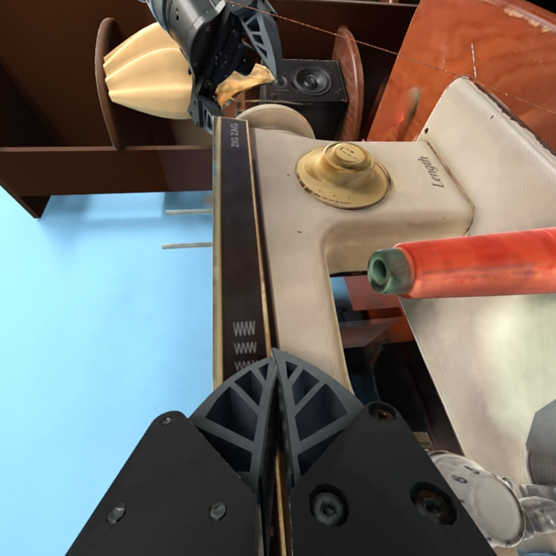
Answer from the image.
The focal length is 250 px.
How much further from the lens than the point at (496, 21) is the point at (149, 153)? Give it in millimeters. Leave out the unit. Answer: 390
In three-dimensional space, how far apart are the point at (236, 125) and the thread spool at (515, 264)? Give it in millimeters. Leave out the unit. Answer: 226
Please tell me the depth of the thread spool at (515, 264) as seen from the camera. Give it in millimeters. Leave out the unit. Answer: 117
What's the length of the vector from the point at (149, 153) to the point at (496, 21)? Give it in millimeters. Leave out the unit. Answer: 651
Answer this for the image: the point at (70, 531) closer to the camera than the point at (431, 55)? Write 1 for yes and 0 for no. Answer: 0
